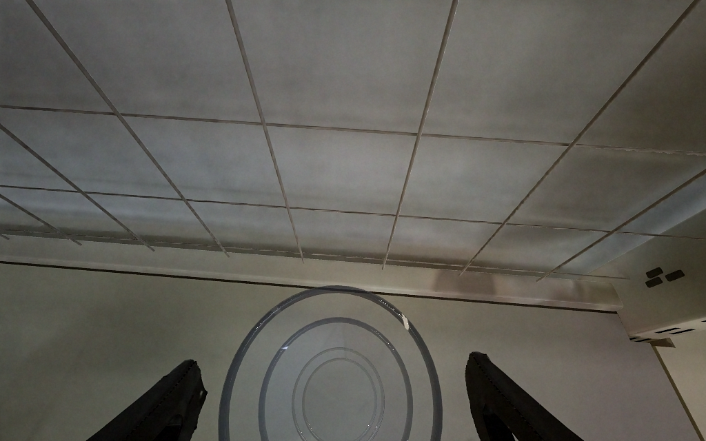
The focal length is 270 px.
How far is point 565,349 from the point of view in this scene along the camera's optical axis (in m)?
0.210

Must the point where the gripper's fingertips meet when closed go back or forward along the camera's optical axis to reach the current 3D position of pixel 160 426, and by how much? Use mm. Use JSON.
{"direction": "back", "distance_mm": 22}

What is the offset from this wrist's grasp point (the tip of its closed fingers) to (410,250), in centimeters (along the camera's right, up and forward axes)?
(6.6, 1.9, 18.9)

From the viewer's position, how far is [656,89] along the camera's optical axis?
13.2cm

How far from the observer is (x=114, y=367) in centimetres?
19.6

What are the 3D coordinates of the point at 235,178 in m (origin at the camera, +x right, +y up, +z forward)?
(-0.092, 0.033, 0.209)

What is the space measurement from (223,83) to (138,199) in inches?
6.54

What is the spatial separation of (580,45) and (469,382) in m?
0.149

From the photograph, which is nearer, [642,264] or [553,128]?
[553,128]

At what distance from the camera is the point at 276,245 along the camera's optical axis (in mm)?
295

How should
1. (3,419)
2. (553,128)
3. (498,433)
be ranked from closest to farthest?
(498,433) < (553,128) < (3,419)

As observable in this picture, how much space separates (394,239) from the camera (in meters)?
0.266

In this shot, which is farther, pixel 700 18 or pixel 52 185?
pixel 52 185

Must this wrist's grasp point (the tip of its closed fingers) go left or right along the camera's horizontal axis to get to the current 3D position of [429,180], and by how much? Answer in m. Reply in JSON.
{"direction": "right", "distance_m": 0.061}

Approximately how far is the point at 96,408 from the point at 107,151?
17.9 centimetres

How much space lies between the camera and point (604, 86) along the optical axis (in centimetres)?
13.3

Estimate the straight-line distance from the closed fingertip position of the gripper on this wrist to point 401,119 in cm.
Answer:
13.2

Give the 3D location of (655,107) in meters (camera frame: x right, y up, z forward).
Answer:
(0.157, 0.059, 0.139)

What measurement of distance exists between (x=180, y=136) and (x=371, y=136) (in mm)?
127

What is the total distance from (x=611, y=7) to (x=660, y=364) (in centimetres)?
25.6

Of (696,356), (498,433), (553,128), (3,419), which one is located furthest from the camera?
(696,356)

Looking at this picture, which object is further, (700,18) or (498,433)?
(700,18)

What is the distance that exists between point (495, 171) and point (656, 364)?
199mm

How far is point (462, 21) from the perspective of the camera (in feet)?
0.378

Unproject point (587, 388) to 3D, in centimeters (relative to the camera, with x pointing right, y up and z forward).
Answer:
(17.1, -12.3, 19.5)

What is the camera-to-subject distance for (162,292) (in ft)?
0.749

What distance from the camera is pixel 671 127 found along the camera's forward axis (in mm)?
148
